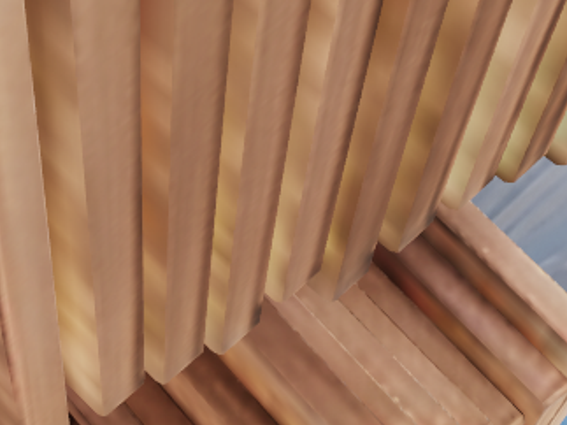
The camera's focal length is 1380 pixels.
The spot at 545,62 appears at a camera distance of 15 cm.
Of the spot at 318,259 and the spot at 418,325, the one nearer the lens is the spot at 318,259.
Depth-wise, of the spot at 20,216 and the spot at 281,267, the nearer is the spot at 20,216.
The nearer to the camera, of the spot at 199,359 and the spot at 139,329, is the spot at 139,329.
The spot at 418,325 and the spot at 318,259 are 9 cm apart.
